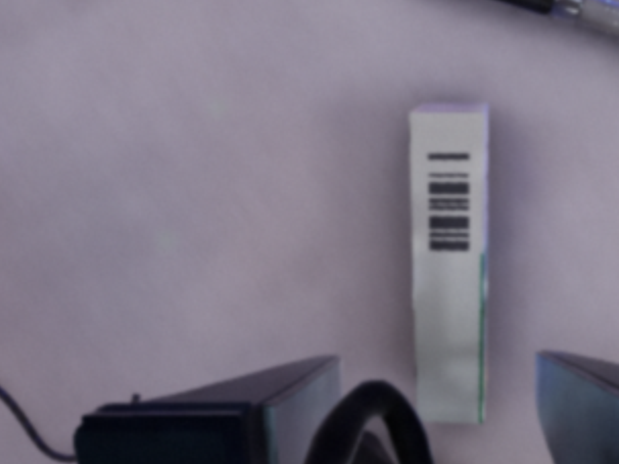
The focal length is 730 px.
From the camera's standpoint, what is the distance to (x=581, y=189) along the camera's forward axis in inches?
8.22

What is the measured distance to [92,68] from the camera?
0.797ft

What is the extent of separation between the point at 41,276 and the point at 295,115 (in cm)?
10.8

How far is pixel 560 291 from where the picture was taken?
218mm

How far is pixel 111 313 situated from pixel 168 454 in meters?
0.154

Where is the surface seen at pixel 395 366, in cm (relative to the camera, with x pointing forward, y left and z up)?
(24.0, -2.9, -4.5)

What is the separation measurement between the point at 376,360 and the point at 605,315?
0.252ft

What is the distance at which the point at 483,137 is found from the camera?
0.611 feet

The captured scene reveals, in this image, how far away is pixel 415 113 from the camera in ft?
0.623

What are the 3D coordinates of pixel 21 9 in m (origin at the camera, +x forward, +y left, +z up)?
(0.245, 0.086, 0.067)

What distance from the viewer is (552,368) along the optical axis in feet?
0.513

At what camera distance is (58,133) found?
0.828ft

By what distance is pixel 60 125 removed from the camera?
25.1 centimetres

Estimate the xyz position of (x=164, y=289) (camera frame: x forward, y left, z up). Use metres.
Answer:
(0.257, 0.048, -0.020)

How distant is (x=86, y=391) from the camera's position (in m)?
0.276
